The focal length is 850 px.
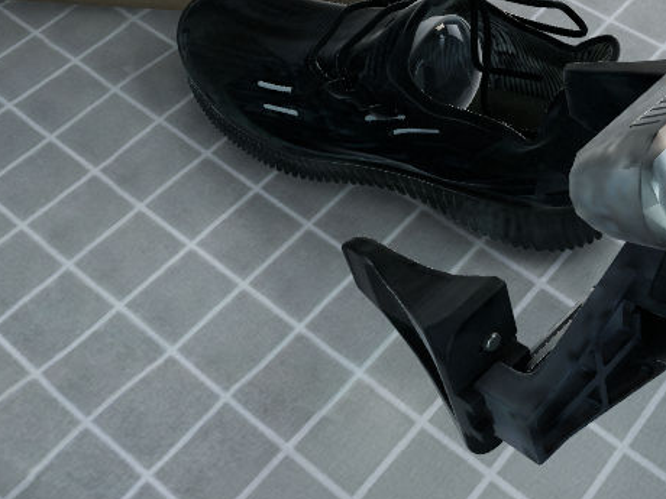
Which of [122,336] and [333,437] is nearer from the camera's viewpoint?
[333,437]

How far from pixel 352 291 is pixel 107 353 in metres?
0.12

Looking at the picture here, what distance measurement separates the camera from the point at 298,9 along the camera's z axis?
0.47 meters

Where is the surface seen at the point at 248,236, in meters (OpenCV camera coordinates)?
(-0.044, -0.007, 0.448)

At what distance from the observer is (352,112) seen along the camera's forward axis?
41.7cm

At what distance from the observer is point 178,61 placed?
0.53 m

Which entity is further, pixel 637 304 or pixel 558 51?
pixel 558 51

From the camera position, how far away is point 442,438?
0.38 m

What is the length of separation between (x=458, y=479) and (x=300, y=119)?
19.5cm

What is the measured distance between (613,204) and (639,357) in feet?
0.30

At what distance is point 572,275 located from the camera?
0.42m

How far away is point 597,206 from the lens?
0.498ft

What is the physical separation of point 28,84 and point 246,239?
180 millimetres

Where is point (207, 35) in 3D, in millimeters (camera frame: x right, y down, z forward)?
(-68, -118, 474)

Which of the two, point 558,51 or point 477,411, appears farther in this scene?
point 558,51

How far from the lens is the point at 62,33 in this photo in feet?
1.79

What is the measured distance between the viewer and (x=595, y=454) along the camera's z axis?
1.200 feet
